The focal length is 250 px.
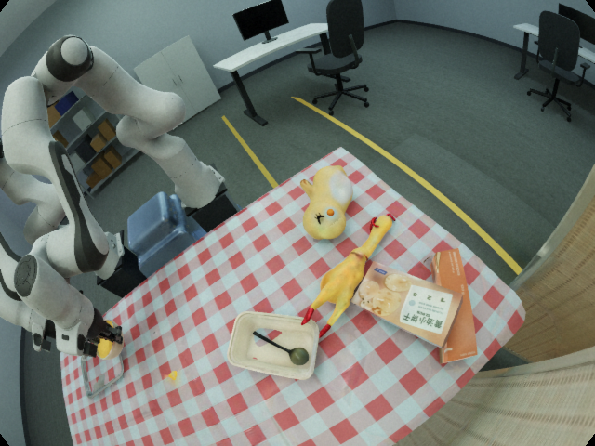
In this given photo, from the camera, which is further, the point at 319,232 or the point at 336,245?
the point at 336,245

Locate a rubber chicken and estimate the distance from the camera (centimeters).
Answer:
[344,288], 46.2 centimeters

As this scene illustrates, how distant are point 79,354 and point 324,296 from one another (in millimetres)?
492

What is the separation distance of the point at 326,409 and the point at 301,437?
77 millimetres

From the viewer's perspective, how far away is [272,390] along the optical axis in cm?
42.5

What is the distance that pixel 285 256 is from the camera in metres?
0.61

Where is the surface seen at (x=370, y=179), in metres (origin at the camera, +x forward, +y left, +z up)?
(0.674, -0.204, 0.121)

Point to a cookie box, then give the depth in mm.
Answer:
(403,302), 394 mm

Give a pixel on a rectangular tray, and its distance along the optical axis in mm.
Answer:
(100,384), 505 mm

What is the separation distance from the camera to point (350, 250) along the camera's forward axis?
56.4cm

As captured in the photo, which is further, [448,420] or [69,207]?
[448,420]

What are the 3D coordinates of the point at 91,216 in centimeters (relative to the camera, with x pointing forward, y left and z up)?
(35.9, 38.5, 1.3)

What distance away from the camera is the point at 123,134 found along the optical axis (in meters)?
0.57

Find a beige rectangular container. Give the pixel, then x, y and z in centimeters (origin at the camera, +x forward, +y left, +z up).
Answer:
(266,357), at (47.0, 6.5, -28.0)

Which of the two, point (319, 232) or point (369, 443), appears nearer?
point (369, 443)

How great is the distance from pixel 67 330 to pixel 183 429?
13.23 inches

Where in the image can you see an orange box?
(451, 268)

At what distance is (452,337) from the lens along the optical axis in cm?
34.2

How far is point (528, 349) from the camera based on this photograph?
640 mm

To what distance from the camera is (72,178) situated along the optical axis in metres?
0.32

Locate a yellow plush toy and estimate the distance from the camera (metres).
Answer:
(330, 195), 0.563 metres

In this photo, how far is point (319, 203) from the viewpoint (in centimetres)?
54.9

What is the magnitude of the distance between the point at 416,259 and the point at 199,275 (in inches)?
21.68
